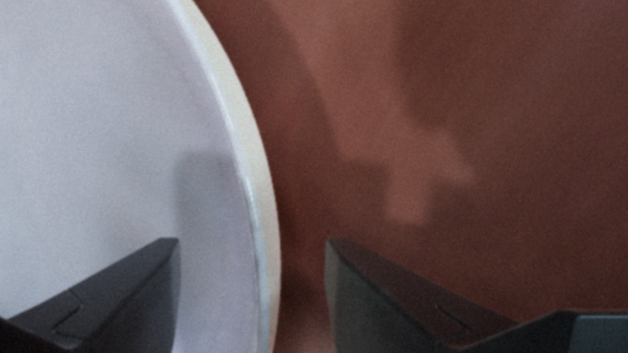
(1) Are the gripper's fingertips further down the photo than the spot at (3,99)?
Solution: Yes.
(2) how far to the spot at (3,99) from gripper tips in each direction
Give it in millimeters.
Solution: Left: 88 millimetres, then up: 18 millimetres, then forward: 93 millimetres.
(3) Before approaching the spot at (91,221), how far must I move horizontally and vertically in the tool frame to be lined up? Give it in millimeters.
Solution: Left: 53 millimetres, then down: 20 millimetres.
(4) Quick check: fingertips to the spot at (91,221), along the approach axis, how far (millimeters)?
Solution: 69 millimetres.
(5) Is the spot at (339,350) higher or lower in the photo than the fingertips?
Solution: Lower.
